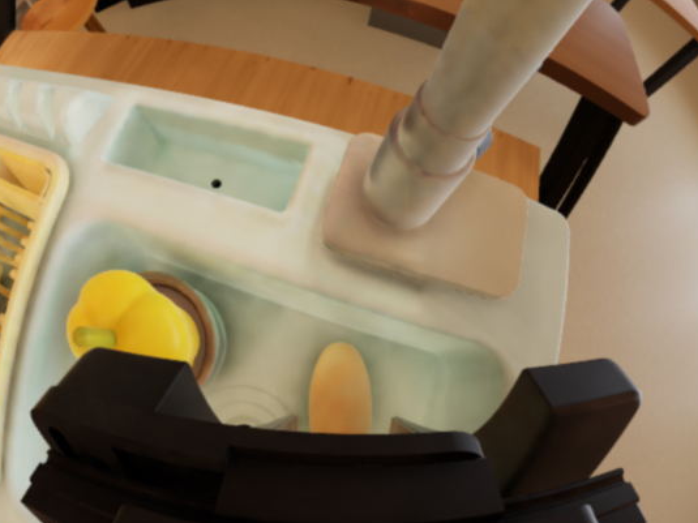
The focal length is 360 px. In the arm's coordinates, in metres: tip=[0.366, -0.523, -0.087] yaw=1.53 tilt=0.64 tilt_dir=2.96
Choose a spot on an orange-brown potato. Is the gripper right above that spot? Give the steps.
Orange-brown potato: at (333, 414)
Where the gripper would land: (342, 421)
Error right in the image: about -0.004 m
Error up in the image: about 0.004 m
Image right, in the arm's axes = (cos(yaw), sin(yaw)) = (cos(1.53), sin(1.53)) = (0.041, 0.999)
Image up, in the arm's axes = (-sin(yaw), cos(yaw)) = (-0.999, 0.041)
Move = error right * image right + error up * image up = -0.004 * (0.041, 0.999) + 0.004 * (-0.999, 0.041) = (-0.004, -0.004) m
New position = tip + move = (0.366, -0.523) + (-0.004, -0.004) = (0.362, -0.527) m
Length of the move = sqrt((-0.004)^2 + (-0.004)^2) = 0.006 m
Lined up (within 0.02 m)? 0.006 < 0.02, so yes
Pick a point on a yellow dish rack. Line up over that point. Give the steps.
Yellow dish rack: at (5, 168)
Where the gripper would land: (342, 421)
Error right in the image: about -0.197 m
Error up in the image: about 0.110 m
Image right, in the arm's axes = (cos(yaw), sin(yaw)) = (cos(1.53), sin(1.53)) = (0.041, 0.999)
Image up, in the arm's axes = (-sin(yaw), cos(yaw)) = (-0.999, 0.041)
Move = error right * image right + error up * image up = -0.197 * (0.041, 0.999) + 0.110 * (-0.999, 0.041) = (-0.118, -0.192) m
New position = tip + move = (0.366, -0.523) + (-0.118, -0.192) = (0.248, -0.715) m
Length of the move = sqrt((-0.118)^2 + (-0.192)^2) = 0.225 m
Lined up before moving (within 0.02 m)? 0.225 >= 0.02, so no
